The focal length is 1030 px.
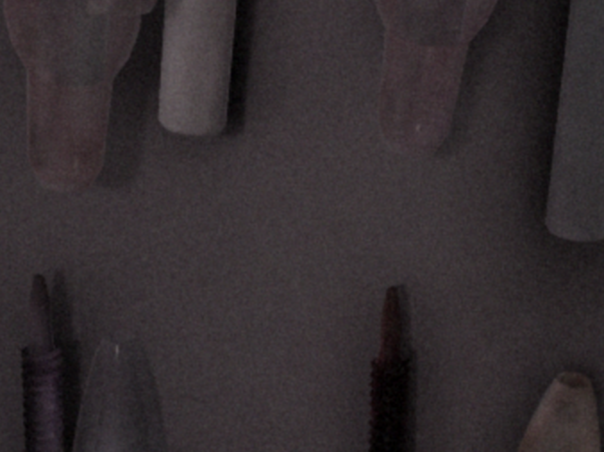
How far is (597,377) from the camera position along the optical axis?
0.105 metres

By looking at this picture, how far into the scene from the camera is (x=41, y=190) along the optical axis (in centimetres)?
10.0

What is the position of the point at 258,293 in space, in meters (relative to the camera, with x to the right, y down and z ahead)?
(-0.004, 0.007, 0.103)

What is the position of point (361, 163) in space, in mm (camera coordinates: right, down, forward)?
(6, -6, 98)

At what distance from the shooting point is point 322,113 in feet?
0.315

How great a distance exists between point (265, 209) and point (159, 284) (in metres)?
0.013

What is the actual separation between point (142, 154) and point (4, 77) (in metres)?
0.014

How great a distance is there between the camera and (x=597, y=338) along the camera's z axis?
103mm

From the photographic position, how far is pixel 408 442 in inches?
4.27

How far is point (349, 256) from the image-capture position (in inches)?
3.98

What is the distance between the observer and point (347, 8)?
9.3 cm

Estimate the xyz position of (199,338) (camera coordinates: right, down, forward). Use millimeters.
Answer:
(-10, 11, 105)

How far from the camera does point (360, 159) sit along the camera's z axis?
97 mm

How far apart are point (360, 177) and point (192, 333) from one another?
0.024 metres

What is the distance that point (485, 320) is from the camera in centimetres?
10.3
